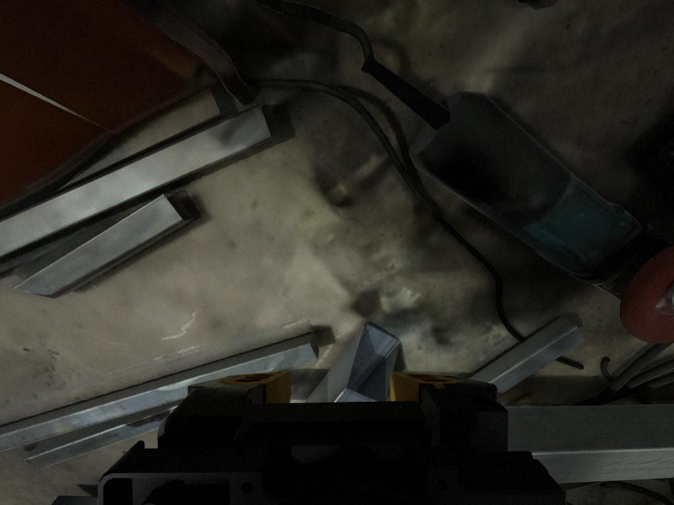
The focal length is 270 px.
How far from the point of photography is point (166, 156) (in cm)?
22.2

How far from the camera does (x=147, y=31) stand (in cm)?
14.8

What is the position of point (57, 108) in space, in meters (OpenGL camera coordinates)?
(-0.177, 0.091, -0.174)

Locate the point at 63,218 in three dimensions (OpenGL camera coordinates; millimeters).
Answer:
(-236, 29, -237)

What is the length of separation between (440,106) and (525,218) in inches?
4.30

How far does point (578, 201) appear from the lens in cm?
20.8

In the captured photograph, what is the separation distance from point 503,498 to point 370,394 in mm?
288

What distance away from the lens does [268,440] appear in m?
0.07

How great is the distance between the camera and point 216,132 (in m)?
0.22

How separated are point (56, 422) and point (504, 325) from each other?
1.718 ft

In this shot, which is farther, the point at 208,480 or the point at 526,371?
the point at 526,371

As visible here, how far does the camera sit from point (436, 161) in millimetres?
198

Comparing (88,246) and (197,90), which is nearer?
(197,90)

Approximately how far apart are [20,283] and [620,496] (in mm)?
801

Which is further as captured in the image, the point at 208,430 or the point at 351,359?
the point at 351,359

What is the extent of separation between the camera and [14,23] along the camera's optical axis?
115mm

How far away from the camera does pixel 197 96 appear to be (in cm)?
21.6
